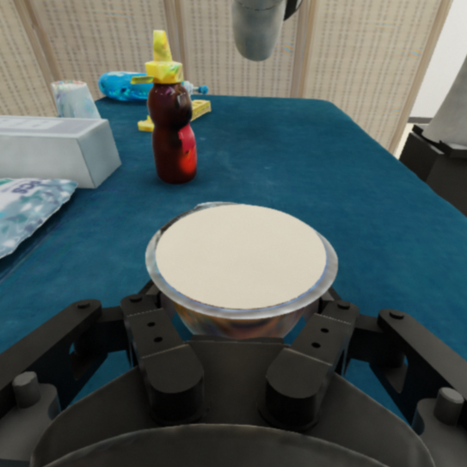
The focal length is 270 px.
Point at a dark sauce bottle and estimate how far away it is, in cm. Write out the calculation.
Location: (168, 124)
Endpoints: (151, 135), (192, 131)
Apparent size = √((192 − 151)² + (135 − 131)²) = 41 px
Real size ≈ 4.9 cm
Depth = focal length × real size ÷ apparent size = 270 × 4.9 ÷ 41 = 32.3 cm
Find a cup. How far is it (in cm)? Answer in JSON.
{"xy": [263, 291], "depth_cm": 10.7}
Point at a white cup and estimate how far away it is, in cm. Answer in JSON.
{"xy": [72, 90], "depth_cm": 40.8}
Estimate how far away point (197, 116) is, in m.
0.625
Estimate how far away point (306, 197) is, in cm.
33.5
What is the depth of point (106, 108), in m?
0.683
